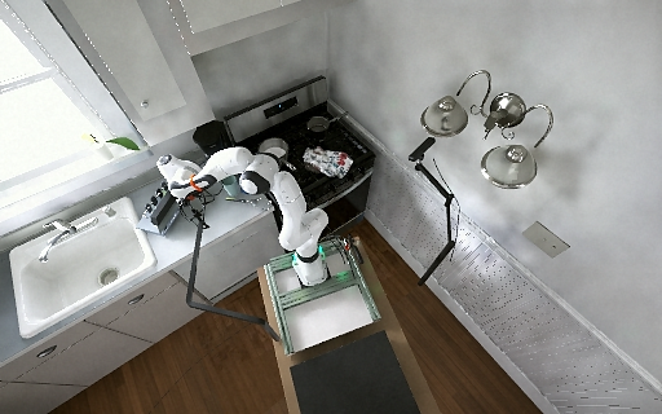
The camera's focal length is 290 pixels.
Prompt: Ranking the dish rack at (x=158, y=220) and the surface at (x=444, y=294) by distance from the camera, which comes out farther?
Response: The surface at (x=444, y=294)

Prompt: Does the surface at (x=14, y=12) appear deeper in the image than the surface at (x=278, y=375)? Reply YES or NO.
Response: NO

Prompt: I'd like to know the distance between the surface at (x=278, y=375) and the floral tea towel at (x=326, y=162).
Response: 1.52 m

